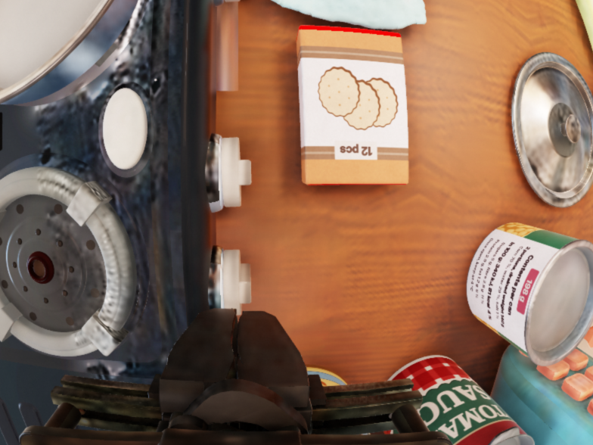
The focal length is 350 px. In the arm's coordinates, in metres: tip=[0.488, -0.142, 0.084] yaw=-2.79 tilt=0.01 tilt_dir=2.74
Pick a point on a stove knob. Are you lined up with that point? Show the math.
Stove knob: at (230, 160)
Where the gripper would land: (240, 313)
Gap right in the image ~ -0.003 m
Gap up in the image ~ 0.065 m
Image right, in the arm's axes = (cos(yaw), sin(yaw)) = (cos(-2.79), sin(-2.79)) = (-0.939, -0.344)
Image up, in the arm's axes = (-sin(yaw), cos(yaw)) = (0.344, -0.939)
Move = gap right * image right + gap up * image up = -0.003 * (-0.939, -0.344) + 0.065 * (0.344, -0.939) = (0.025, -0.060) m
Goal = tip + move = (0.488, -0.142) + (0.025, -0.060) = (0.513, -0.202) m
Length of the move = sqrt(0.025**2 + (-0.060)**2) = 0.065 m
Lined up (within 0.02 m)? 0.065 >= 0.02, so no
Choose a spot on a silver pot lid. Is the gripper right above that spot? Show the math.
Silver pot lid: at (544, 147)
Where the gripper would land: (240, 313)
Gap right in the image ~ 0.184 m
Gap up in the image ~ 0.083 m
Image right, in the arm's axes = (cos(yaw), sin(yaw)) = (cos(-2.79), sin(-2.79)) = (-0.939, -0.344)
Image up, in the arm's axes = (-sin(yaw), cos(yaw)) = (0.344, -0.939)
Move = gap right * image right + gap up * image up = 0.184 * (-0.939, -0.344) + 0.083 * (0.344, -0.939) = (-0.144, -0.141) m
Goal = tip + move = (0.488, -0.142) + (-0.144, -0.141) = (0.344, -0.283) m
Length of the move = sqrt((-0.144)**2 + (-0.141)**2) = 0.202 m
Lined up (within 0.02 m)? 0.202 >= 0.02, so no
